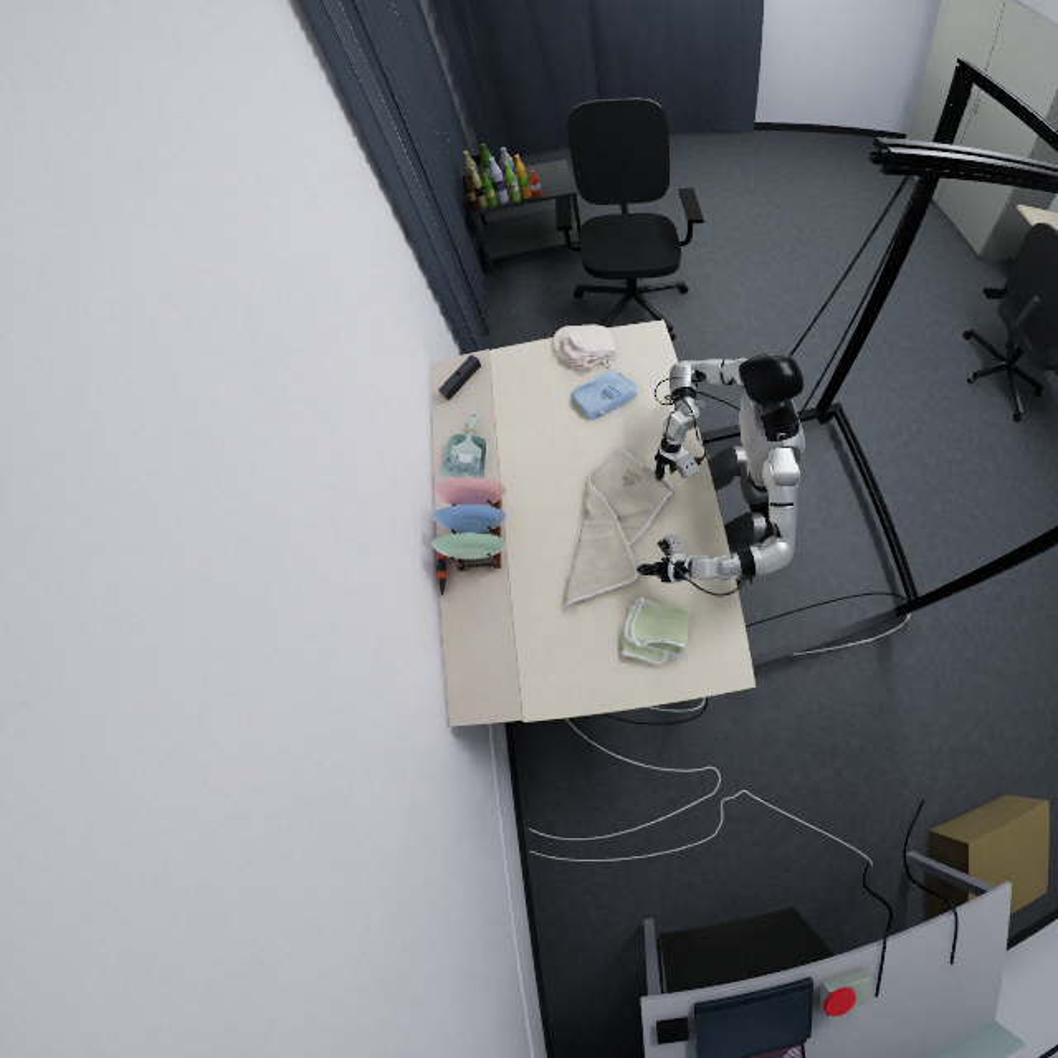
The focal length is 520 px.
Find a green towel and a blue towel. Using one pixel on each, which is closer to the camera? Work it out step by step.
Green towel: at (650, 624), depth ≈ 128.3 cm
Blue towel: at (609, 390), depth ≈ 152.5 cm
Comparison: 128.3 < 152.5
Answer: green towel
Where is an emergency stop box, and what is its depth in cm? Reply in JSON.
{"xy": [832, 994], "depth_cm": 82.3}
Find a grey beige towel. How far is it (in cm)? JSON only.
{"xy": [610, 533], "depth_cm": 139.7}
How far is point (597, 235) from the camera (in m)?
2.23
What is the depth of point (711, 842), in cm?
171.3
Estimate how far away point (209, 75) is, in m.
0.52
